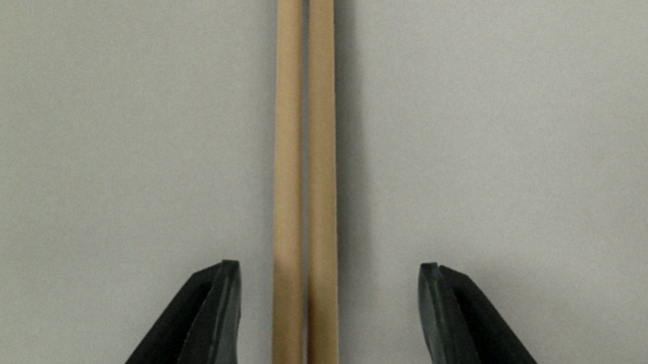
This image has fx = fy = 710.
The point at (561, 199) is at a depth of one hundred fifty-six millimetres.
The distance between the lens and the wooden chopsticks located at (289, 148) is one hundred forty-three millimetres.
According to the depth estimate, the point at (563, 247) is one hundred fifty-four millimetres from the camera.
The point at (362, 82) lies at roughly one hundred sixty millimetres from the camera.
